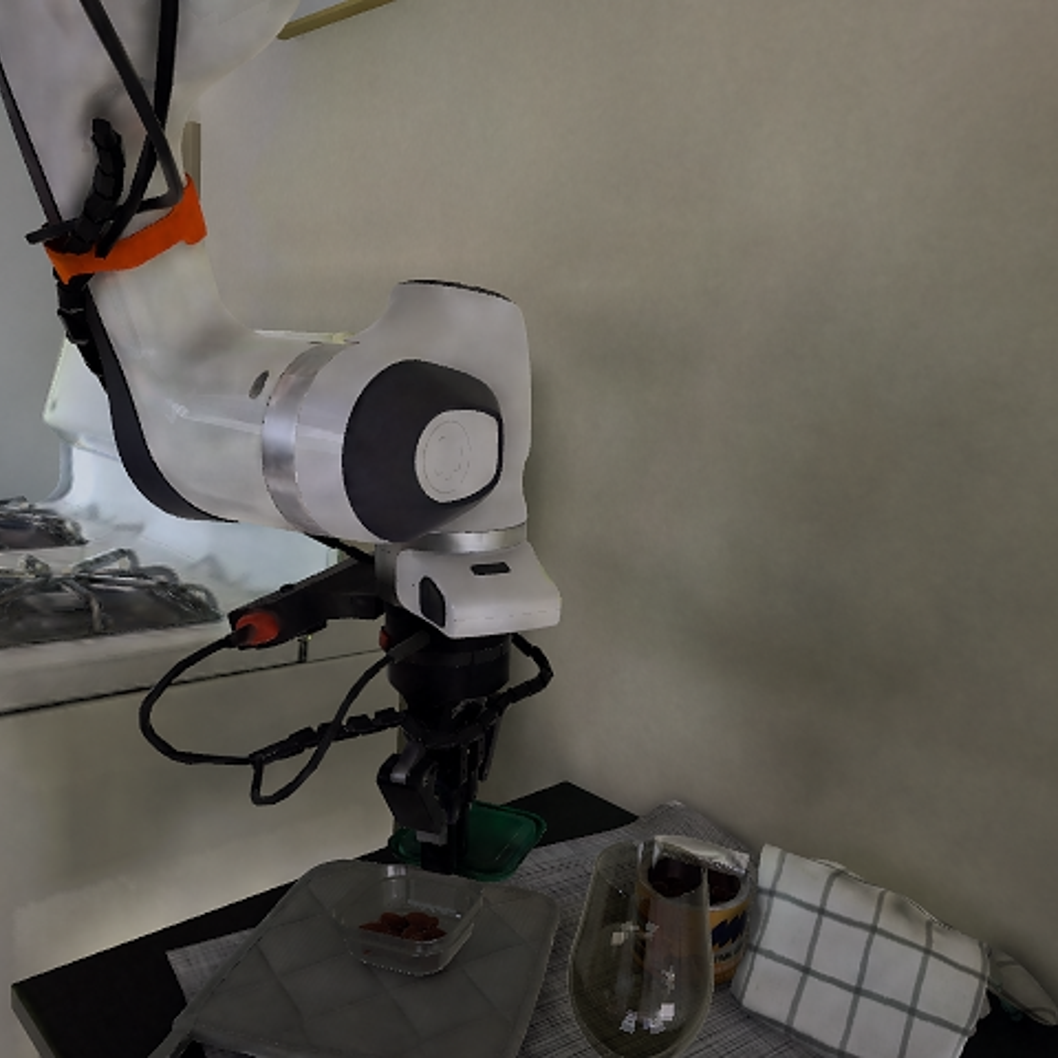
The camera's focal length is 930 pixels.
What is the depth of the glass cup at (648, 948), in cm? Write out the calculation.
Physical size: about 8.5 cm
Edges: (570, 948), (711, 948)
Size in the image = 711 - 570 = 141 px
Distance = focal length * physical size / size in the image = 930 * 8.5 / 141 = 56.1 cm
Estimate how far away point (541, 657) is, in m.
0.596
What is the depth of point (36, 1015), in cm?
57.6
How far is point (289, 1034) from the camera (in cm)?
56.3
